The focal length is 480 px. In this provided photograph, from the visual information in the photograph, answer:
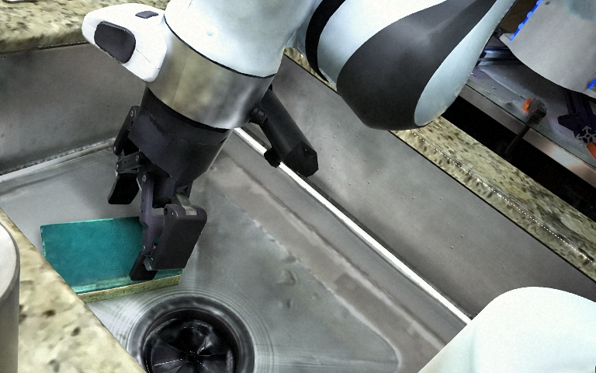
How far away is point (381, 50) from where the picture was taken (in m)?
0.311

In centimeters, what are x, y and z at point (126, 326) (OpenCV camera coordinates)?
(-15.1, 12.3, 42.3)

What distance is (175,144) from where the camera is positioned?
0.355 meters

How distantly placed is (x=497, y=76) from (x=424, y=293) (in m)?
0.453

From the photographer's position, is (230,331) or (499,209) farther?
(499,209)

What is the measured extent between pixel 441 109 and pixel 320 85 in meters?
0.267

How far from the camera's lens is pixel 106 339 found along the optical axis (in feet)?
0.783

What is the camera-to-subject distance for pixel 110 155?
1.842 ft

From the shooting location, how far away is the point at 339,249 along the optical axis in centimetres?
59.0

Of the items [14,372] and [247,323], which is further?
[247,323]

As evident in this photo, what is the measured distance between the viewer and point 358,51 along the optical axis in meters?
0.322

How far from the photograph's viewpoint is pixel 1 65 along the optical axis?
407 mm

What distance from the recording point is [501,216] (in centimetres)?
51.2

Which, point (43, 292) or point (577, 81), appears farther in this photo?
point (577, 81)

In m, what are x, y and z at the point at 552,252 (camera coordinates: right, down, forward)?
(0.261, 0.068, 0.493)

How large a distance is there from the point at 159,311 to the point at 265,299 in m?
0.108

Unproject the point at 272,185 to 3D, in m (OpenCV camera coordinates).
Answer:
(-0.034, -0.002, 0.631)

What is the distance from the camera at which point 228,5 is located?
294mm

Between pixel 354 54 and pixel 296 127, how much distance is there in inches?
4.08

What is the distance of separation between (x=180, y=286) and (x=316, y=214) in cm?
21.1

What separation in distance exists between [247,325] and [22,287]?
258 millimetres

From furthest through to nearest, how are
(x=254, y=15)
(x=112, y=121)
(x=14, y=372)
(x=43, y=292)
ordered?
(x=112, y=121), (x=254, y=15), (x=43, y=292), (x=14, y=372)

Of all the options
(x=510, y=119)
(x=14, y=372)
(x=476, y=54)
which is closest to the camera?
(x=14, y=372)
